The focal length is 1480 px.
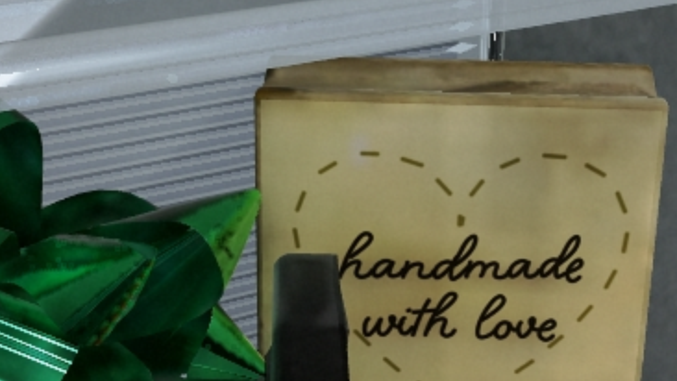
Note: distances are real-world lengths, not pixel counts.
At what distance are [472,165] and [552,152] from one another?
0.033 ft

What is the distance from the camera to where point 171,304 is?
0.188 m

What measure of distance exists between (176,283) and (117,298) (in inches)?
0.90

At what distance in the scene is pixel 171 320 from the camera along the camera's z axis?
0.188m

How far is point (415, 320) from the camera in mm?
195

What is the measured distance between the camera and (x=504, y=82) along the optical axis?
0.640ft

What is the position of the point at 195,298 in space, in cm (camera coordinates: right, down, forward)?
(-1.8, 1.4, 18.7)

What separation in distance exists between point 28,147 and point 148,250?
0.023m

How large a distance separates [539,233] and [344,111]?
0.097 ft

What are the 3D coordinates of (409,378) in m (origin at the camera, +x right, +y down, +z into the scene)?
(0.010, 0.025, 0.198)

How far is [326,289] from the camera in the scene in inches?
5.96

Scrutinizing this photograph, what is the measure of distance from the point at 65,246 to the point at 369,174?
40 millimetres

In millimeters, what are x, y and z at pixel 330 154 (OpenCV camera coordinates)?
(-1, -5, 188)

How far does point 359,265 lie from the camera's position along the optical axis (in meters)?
0.193

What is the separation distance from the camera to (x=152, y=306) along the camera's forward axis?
0.619ft

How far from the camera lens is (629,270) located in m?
0.190

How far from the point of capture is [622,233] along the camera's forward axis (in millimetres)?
189
